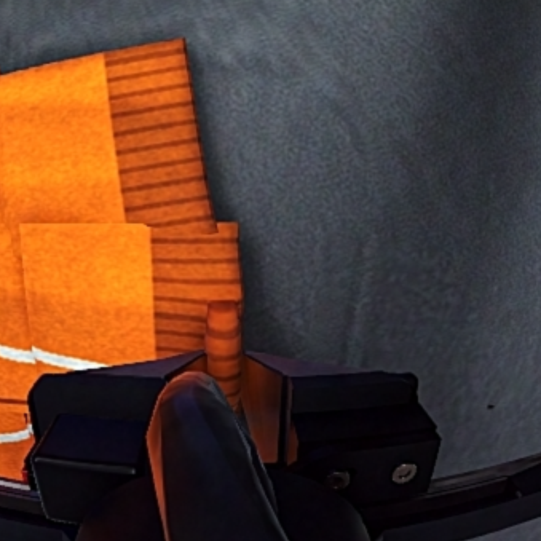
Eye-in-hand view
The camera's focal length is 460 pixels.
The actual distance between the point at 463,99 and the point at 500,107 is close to 19 millimetres.
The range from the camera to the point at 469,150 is 176 millimetres.
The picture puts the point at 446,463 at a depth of 211 millimetres.
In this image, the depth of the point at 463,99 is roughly 171 millimetres.
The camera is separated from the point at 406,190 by 178 millimetres.
